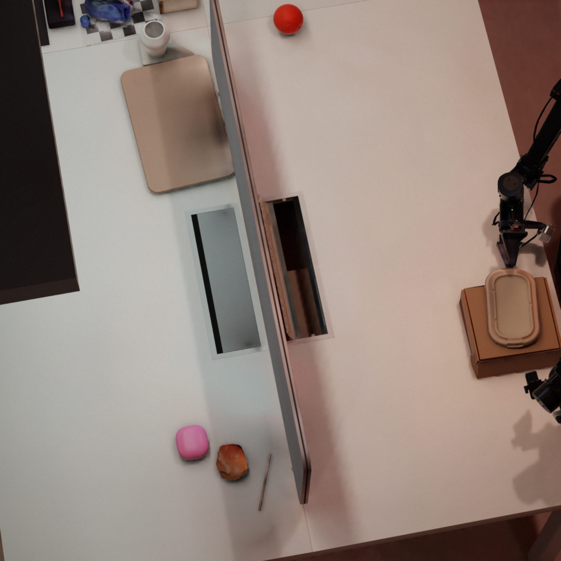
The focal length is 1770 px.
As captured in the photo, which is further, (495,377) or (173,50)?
(173,50)

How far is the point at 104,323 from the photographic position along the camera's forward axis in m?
4.272

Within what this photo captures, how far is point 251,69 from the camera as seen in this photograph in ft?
14.868

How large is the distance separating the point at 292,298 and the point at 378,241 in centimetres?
25.7

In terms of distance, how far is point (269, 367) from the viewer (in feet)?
13.884

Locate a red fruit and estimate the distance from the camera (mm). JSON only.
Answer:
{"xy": [289, 19], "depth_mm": 4508}

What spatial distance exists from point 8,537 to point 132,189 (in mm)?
916

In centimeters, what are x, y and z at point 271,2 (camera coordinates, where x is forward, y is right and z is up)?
(460.5, -2.4, 72.2)

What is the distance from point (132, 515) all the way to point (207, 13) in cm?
133.8

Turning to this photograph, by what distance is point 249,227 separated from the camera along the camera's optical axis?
419.6cm

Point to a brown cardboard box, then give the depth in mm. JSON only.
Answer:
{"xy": [548, 339], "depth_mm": 4197}

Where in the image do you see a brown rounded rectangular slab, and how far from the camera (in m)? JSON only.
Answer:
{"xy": [195, 126], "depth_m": 4.452}

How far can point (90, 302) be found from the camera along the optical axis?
14.082 ft

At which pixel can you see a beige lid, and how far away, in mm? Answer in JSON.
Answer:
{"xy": [510, 303], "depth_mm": 4220}

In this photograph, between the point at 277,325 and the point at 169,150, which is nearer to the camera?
the point at 277,325

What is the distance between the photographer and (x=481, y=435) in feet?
13.681

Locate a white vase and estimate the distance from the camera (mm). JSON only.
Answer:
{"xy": [155, 31], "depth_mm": 4511}

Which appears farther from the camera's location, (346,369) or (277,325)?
(346,369)

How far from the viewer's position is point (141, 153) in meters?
4.424

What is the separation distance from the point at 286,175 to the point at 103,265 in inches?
20.12

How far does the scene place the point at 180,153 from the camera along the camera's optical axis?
442.5cm

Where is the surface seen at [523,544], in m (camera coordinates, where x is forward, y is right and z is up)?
(4.836, 0.661, -0.719)
